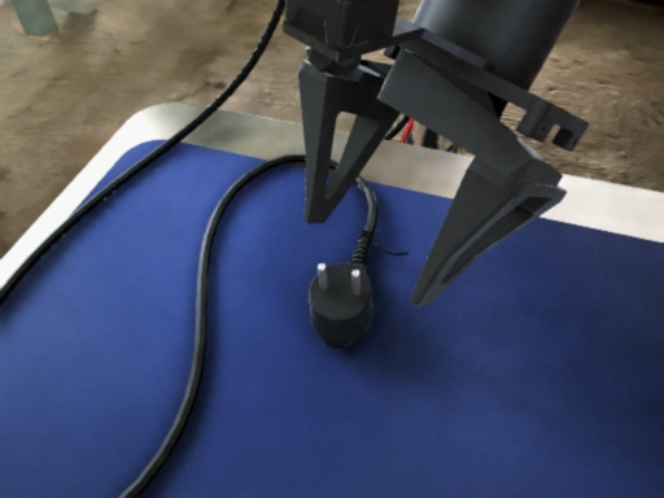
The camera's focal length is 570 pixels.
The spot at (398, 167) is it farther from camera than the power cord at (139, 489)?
Yep
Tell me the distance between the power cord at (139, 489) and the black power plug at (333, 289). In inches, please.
Approximately 4.8 in
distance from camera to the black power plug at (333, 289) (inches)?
Approximately 10.9 in
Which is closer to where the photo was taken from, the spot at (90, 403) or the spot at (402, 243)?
The spot at (90, 403)
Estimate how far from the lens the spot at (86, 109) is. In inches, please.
Approximately 27.7 in
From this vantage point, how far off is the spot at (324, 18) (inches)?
Approximately 6.4 in
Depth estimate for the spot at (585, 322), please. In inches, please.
Approximately 11.5 in
